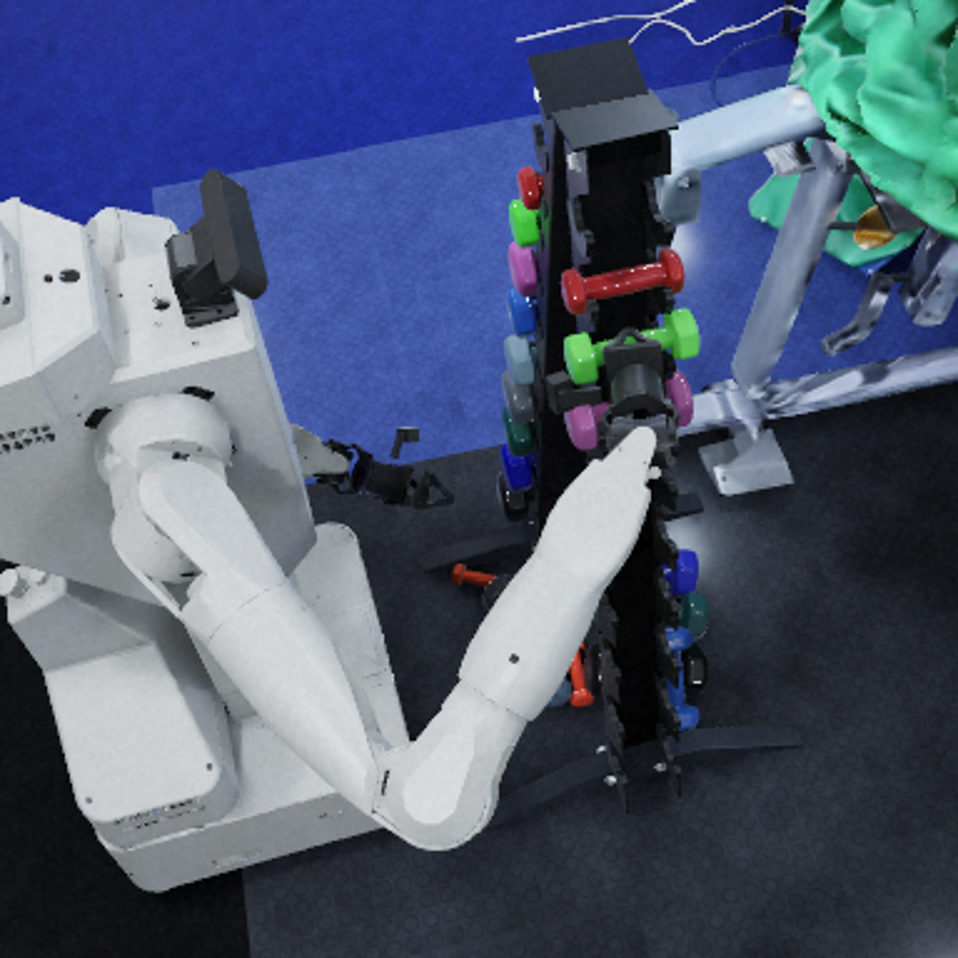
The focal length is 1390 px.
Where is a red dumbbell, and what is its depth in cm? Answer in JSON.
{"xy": [570, 293], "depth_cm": 161.5}
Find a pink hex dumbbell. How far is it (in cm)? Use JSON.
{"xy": [525, 278], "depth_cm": 189.0}
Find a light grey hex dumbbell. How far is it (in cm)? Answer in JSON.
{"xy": [515, 348], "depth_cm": 208.9}
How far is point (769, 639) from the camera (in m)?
2.551
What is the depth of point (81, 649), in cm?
202.9
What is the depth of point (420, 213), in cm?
324.2
